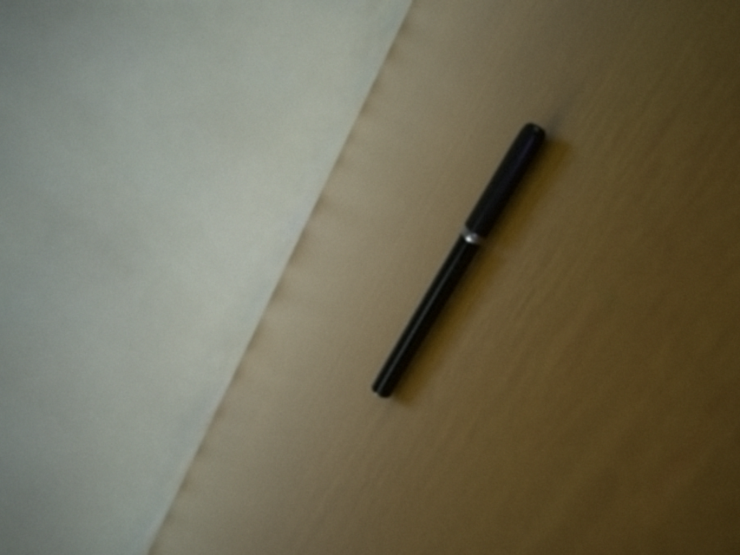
Depth-wise, of the black pen located at 411,337 and the surface at 678,198, the nearer is the surface at 678,198.
Measured from the camera, the surface at 538,143 is 24.4 centimeters away.
The surface at 261,331 has a depth from the camera of 85.1 centimeters.
The camera is separated from the surface at 335,484 by 32.4 centimeters.
Measured point to point, the black pen located at 411,337 and the surface at 474,139 are 12.0 centimeters apart.
Comparing the surface at 416,66 and the surface at 572,358, the more distant object is the surface at 416,66.
